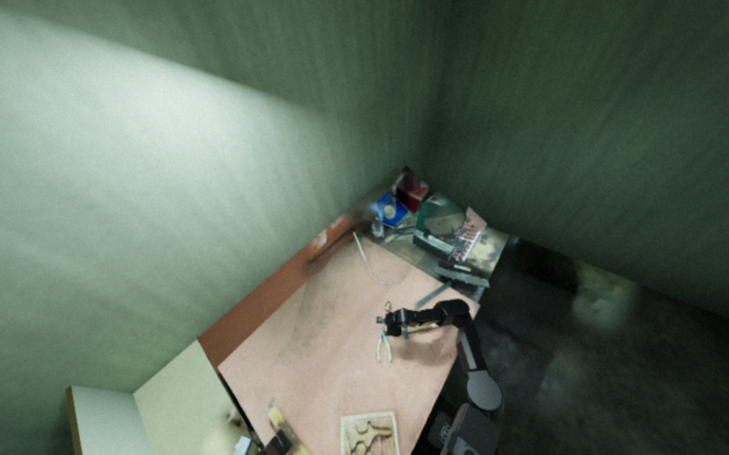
Query: What's the depth of the wooden panel at (x=364, y=431) in this frame in cm? Answer in JSON.
Result: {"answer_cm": 92.4}
Query: What's the depth of the spot at (x=202, y=309) in this frame in cm? Answer in JSON.
Result: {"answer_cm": 126.8}
Query: What's the depth of the spot at (x=36, y=401) in this frame in cm? Answer in JSON.
Result: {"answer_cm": 86.5}
Query: What's the depth of the spot at (x=382, y=433) in this frame in cm? Answer in JSON.
Result: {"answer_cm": 91.5}
Query: What's the depth of the spot at (x=58, y=18) in this frame in cm? Answer in JSON.
Result: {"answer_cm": 57.9}
Query: What's the depth of the spot at (x=419, y=321) in this frame in cm? Answer in JSON.
Result: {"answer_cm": 98.9}
Query: Depth of the spot at (x=172, y=275) from the viewer in cm? Answer in JSON.
Result: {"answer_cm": 106.3}
